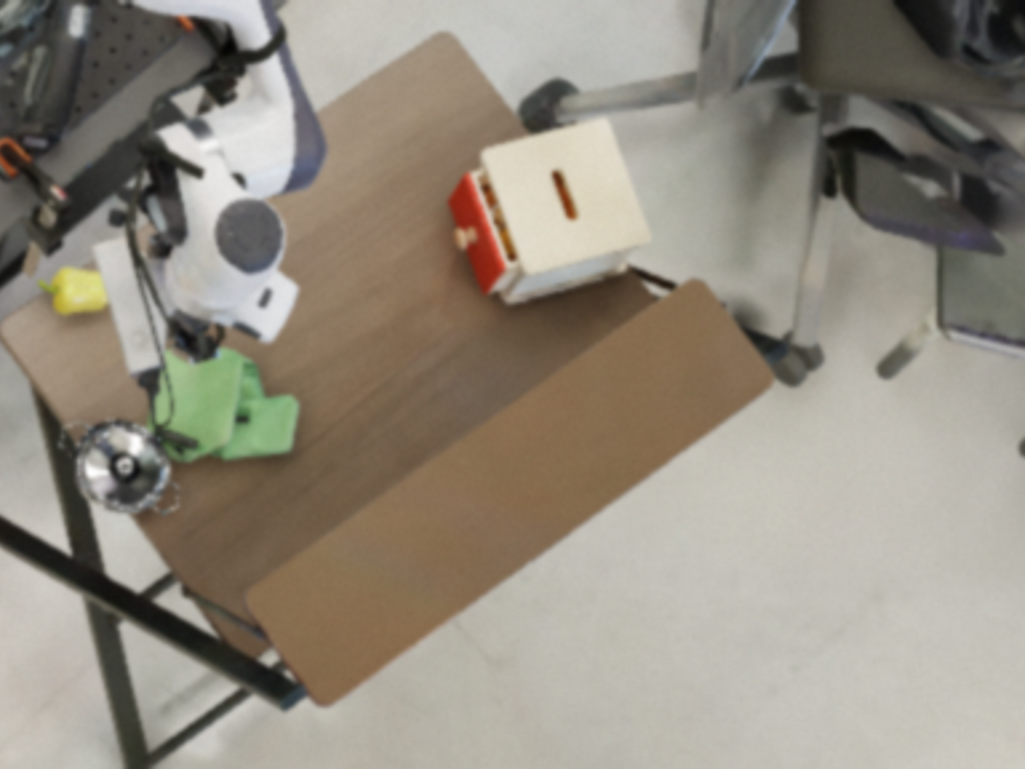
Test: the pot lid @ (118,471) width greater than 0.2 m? no
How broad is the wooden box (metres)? 0.20 m
